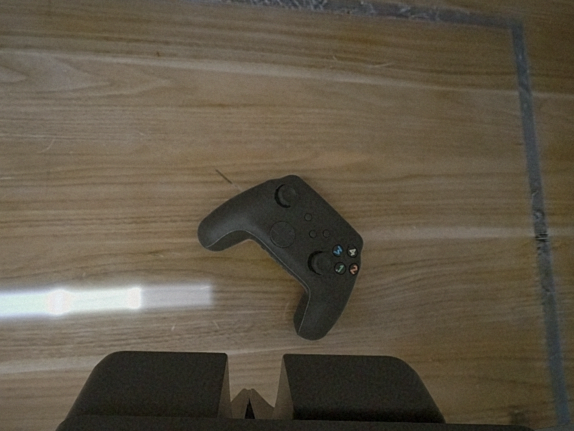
<question>how far to strafe and how far to raise or lower to aim at the point at (544, 414)
Don't use digits.</question>
<answer>Right thirty-three centimetres; down twenty-one centimetres</answer>
<question>Tell me the along-axis distance from the gripper's tips to the black game controller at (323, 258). Don't use digits.</question>
<answer>Thirteen centimetres</answer>
<question>What is the separation between the fingertips and the point at (114, 341)? Don't use digits.</question>
<answer>Eighteen centimetres</answer>
<question>Compute the depth of the point at (544, 414) in camera coordinates. Don't use digits.</question>
<answer>Thirty-six centimetres</answer>
